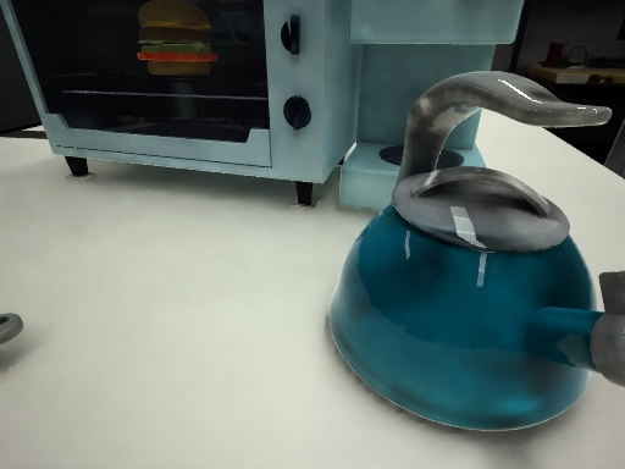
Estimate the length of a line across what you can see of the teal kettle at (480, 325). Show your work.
Physical span: about 7.0 cm
Opposite edges: (460, 427), (495, 251)
Apparent span = sqrt((495 - 460)^2 + (427 - 251)^2) = 179 px
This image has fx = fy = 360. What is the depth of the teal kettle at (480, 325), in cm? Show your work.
Depth = focal length * physical span / apparent span = 360 * 7.0 / 179 = 14.1 cm
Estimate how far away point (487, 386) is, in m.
0.133
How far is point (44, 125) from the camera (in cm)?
37.3
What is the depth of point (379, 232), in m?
0.164
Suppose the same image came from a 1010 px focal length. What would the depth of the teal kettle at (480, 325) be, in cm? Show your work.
Depth = focal length * physical span / apparent span = 1010 * 7.0 / 179 = 39.5 cm
